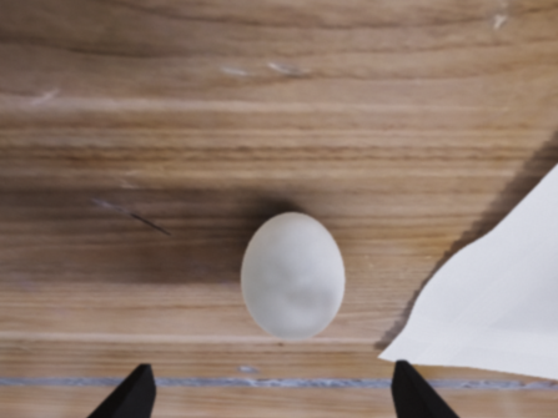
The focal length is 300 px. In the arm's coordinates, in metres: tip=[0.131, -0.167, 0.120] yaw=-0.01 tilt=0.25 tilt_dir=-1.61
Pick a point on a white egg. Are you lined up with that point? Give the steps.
White egg: at (279, 267)
Going straight down, the gripper lands at: (274, 311)
Offset right in the image ~ 0.002 m
Offset up in the image ~ 0.015 m
Image right, in the arm's axes = (cos(yaw), sin(yaw)) = (cos(-0.01), sin(-0.01)) = (1.000, -0.010)
Image up, in the arm's axes = (-sin(yaw), cos(yaw)) = (0.010, 1.000)
Move = offset right * image right + offset up * image up = 0.002 * (1.000, -0.010) + 0.015 * (0.010, 1.000) = (0.002, 0.015) m
New position = tip + move = (0.131, -0.167) + (0.002, 0.015) = (0.133, -0.152) m
Distance to move = sqrt(0.002**2 + 0.015**2) = 0.015 m
Lined up (within 0.02 m)? 0.015 < 0.02, so yes
